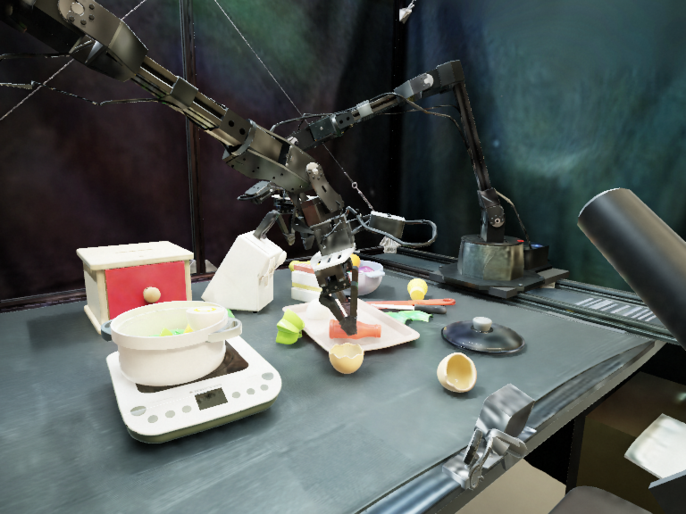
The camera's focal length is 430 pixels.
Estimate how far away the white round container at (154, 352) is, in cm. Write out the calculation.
True size: about 12.0 cm
Opposite edges: (118, 352), (241, 331)
Size in the image = sqrt((241 - 118)^2 + (352 - 331)^2) = 125 px
Distance = focal length * true size / size in the image = 430 * 12.0 / 125 = 41.3 cm
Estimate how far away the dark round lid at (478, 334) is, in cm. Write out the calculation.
True size: about 11.7 cm
Opposite edges: (443, 327), (525, 344)
Size in the image = sqrt((525 - 443)^2 + (344 - 327)^2) = 84 px
Distance = focal length * true size / size in the image = 430 * 11.7 / 84 = 59.9 cm
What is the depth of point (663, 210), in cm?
80.6
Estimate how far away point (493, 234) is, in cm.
86.7
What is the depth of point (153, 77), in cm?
43.5
